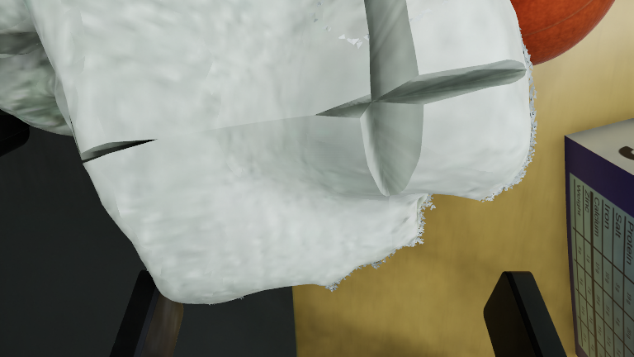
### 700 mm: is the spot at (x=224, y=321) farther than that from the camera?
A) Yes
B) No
A)

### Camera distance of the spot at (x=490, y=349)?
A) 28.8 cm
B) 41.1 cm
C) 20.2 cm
A)

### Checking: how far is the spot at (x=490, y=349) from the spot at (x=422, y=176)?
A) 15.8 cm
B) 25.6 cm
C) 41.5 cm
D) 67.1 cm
B)

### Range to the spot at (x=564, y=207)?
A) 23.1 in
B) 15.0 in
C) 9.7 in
C)

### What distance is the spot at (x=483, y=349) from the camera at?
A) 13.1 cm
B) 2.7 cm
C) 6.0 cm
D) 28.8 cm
D)

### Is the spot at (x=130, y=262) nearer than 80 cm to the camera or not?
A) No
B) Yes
A)

